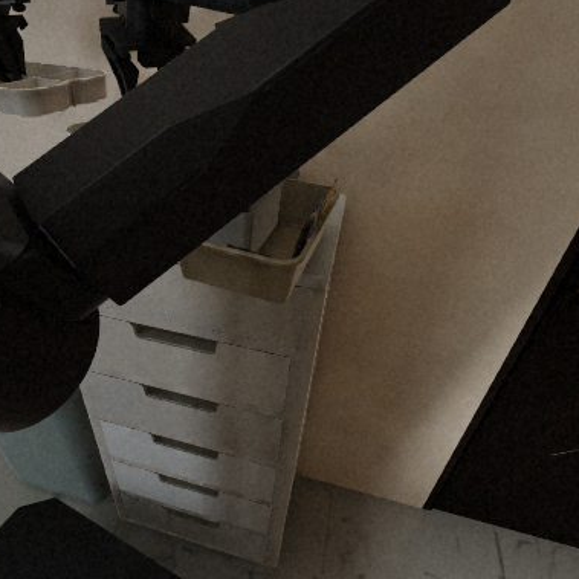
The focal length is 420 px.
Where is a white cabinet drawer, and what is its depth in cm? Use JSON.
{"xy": [246, 483], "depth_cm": 96.8}
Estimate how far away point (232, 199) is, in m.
0.251
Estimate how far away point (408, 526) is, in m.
1.312
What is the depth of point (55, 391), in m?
0.258
